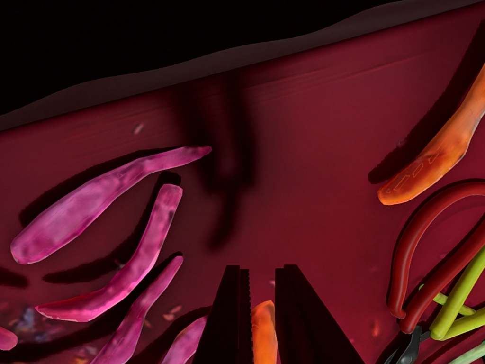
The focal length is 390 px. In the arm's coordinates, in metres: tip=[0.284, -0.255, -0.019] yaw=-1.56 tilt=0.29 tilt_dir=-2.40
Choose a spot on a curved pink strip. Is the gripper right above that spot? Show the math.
Curved pink strip: pixel (169, 203)
Where the gripper would land: (230, 227)
Error right in the image: about -0.028 m
Error up in the image: about 0.018 m
Image right, in the arm's axes = (cos(yaw), sin(yaw)) = (cos(-1.56), sin(-1.56)) = (0.011, -1.000)
Image up, in the arm's axes = (-sin(yaw), cos(yaw)) = (1.000, 0.011)
Move = error right * image right + error up * image up = -0.028 * (0.011, -1.000) + 0.018 * (1.000, 0.011) = (0.018, 0.028) m
Goal = tip + move = (0.284, -0.255) + (0.018, 0.028) = (0.302, -0.227) m
Distance to move = sqrt(0.018^2 + 0.028^2) = 0.033 m
Lined up (within 0.02 m)? 0.033 >= 0.02, so no
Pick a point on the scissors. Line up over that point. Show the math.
Scissors: pixel (469, 251)
Where the gripper would land: (230, 227)
Error right in the image: about 0.131 m
Error up in the image: about -0.022 m
Image right, in the arm's axes = (cos(yaw), sin(yaw)) = (cos(-1.56), sin(-1.56)) = (0.011, -1.000)
Image up, in the arm's axes = (-sin(yaw), cos(yaw)) = (1.000, 0.011)
Move = error right * image right + error up * image up = 0.131 * (0.011, -1.000) + (-0.022) * (1.000, 0.011) = (-0.021, -0.131) m
Goal = tip + move = (0.284, -0.255) + (-0.021, -0.131) = (0.263, -0.386) m
Distance to move = sqrt((-0.021)^2 + (-0.131)^2) = 0.133 m
Lined up before the move (within 0.02 m)? 0.133 >= 0.02, so no
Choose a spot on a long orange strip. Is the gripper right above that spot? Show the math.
Long orange strip: pixel (444, 145)
Where the gripper would land: (230, 227)
Error right in the image: about 0.097 m
Error up in the image: about 0.040 m
Image right, in the arm's axes = (cos(yaw), sin(yaw)) = (cos(-1.56), sin(-1.56)) = (0.011, -1.000)
Image up, in the arm's axes = (-sin(yaw), cos(yaw)) = (1.000, 0.011)
Move = error right * image right + error up * image up = 0.097 * (0.011, -1.000) + 0.040 * (1.000, 0.011) = (0.041, -0.097) m
Goal = tip + move = (0.284, -0.255) + (0.041, -0.097) = (0.325, -0.352) m
Distance to move = sqrt(0.041^2 + (-0.097)^2) = 0.105 m
Lined up (within 0.02 m)? 0.105 >= 0.02, so no
